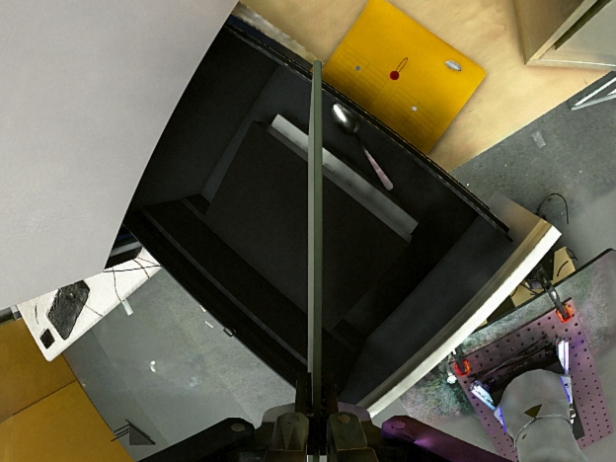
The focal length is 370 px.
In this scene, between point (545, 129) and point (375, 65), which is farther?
point (545, 129)

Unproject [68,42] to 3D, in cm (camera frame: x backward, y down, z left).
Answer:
(-19.1, -12.8, 16.6)

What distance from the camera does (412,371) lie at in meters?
0.322

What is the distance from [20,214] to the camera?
0.251 metres

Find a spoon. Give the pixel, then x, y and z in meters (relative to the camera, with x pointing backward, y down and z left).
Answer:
(344, 115), at (-0.570, -0.186, -0.059)

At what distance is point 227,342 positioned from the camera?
196.5 centimetres

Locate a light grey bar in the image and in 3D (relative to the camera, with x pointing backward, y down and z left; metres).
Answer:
(342,163), at (-0.545, -0.102, -0.052)

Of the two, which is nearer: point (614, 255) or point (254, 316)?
point (254, 316)

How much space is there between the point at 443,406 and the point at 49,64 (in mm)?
931

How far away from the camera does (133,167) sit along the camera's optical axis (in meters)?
0.357

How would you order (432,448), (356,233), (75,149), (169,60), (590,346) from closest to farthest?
(432,448) → (75,149) → (169,60) → (356,233) → (590,346)

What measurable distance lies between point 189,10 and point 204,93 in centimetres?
22.5

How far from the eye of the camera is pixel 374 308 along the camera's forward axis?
2.039 ft

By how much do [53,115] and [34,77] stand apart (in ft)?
0.139

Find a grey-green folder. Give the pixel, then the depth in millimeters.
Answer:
(317, 166), 124 millimeters

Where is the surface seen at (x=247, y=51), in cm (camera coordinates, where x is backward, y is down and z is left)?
(-49.0, -26.5, 9.0)

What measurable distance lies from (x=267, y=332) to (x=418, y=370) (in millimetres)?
252

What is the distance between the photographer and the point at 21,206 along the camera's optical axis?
0.247 metres

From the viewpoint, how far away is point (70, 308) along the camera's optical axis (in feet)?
4.424

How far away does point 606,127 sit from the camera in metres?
1.118
